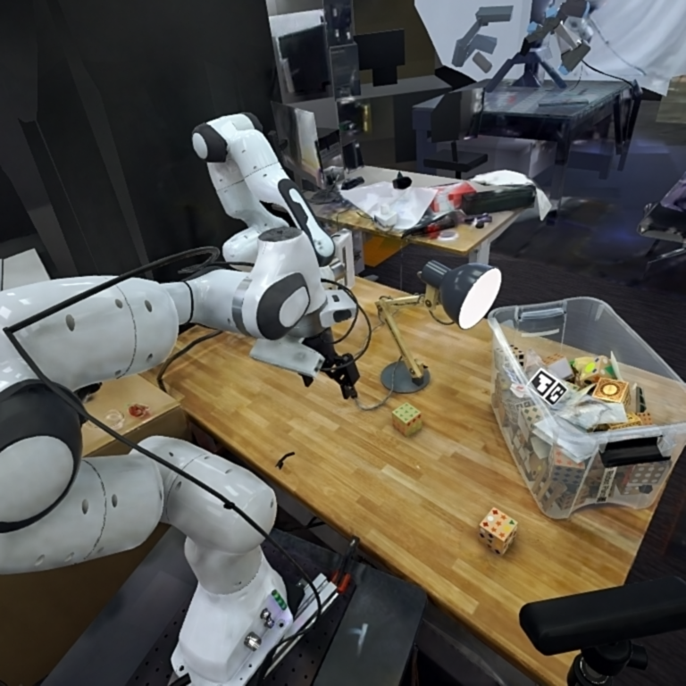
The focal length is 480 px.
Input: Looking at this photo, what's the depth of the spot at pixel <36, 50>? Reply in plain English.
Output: Maybe 1.78 m.
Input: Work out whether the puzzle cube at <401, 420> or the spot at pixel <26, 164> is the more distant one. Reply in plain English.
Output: The spot at pixel <26, 164> is further away.
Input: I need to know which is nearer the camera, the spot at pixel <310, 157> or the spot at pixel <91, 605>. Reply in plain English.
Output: Pretty sure it's the spot at pixel <91, 605>.
